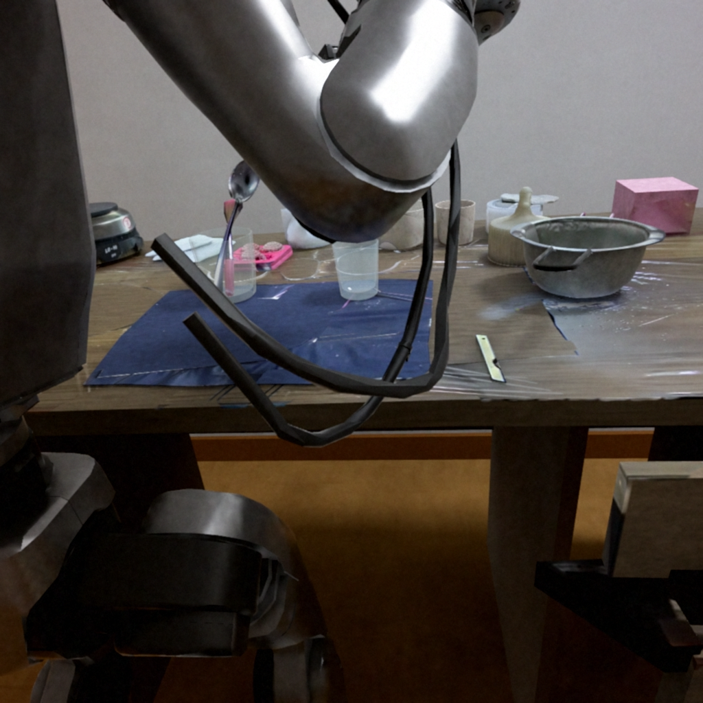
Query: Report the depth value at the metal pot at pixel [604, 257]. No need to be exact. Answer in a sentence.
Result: The z-distance from the camera to the metal pot at pixel [604, 257] is 49 cm.
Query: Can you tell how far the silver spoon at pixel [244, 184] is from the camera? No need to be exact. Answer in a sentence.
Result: The depth of the silver spoon at pixel [244, 184] is 64 cm.
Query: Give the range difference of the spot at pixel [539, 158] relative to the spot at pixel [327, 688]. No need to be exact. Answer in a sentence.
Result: Behind the spot at pixel [327, 688], at a greater camera distance, sits the spot at pixel [539, 158], by 52 cm.
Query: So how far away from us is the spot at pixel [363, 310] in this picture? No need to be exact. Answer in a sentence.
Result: Relative to the camera, the spot at pixel [363, 310] sits at a depth of 56 cm.
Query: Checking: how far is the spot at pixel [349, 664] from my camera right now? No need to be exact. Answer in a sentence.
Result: In camera coordinates, the spot at pixel [349, 664] has a depth of 96 cm.
